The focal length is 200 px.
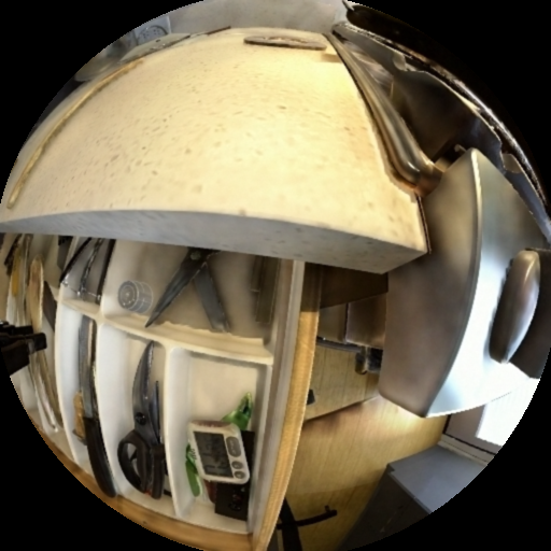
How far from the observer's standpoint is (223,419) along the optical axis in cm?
16.5

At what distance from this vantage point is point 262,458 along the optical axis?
0.124 m

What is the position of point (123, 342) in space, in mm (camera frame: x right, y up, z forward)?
(-181, -80, 174)

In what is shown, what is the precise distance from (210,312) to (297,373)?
0.386 ft

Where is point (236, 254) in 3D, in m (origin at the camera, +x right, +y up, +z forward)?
(-0.043, 0.023, 0.212)

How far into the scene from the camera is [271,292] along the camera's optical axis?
19.2 cm

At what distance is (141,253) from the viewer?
202 millimetres

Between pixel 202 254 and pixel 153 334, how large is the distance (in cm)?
9.0

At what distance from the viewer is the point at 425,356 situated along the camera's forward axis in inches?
2.16

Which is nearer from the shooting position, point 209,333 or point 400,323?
point 400,323

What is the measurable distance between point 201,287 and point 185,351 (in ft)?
0.223

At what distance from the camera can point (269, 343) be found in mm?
185

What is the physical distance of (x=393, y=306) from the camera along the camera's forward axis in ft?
0.276

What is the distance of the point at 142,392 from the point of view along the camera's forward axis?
157mm

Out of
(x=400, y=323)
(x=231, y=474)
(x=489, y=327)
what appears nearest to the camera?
(x=489, y=327)

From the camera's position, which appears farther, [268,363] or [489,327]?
[268,363]

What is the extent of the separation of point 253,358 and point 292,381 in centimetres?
4.8

